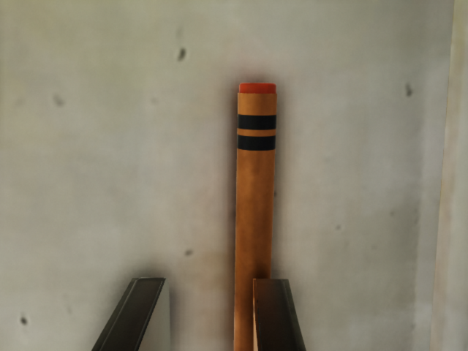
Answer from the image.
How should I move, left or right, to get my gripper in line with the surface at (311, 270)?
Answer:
right
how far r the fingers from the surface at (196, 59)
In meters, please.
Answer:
0.055
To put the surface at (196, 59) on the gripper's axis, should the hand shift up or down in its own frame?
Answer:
up
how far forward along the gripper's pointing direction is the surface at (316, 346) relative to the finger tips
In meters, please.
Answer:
0.011
